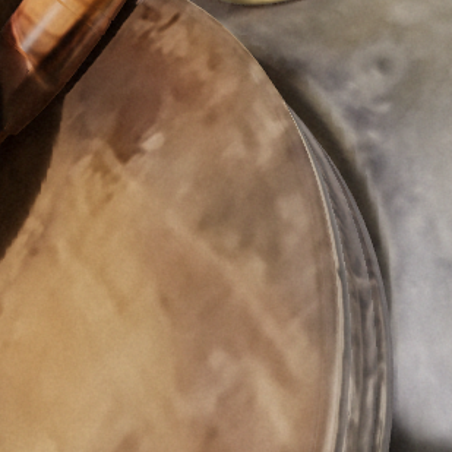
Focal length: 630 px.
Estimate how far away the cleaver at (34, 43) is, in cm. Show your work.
Real size ≈ 3.7 cm
Edge pixels: (7, 22), (74, 73)
Size in the image = √((74 - 7)² + (73 - 22)²) = 84 px
Distance from the camera = focal length × real size / size in the image = 630 × 3.7 / 84 = 27.8 cm
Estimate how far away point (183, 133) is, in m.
0.259
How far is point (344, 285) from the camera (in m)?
0.218
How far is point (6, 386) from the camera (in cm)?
27.1
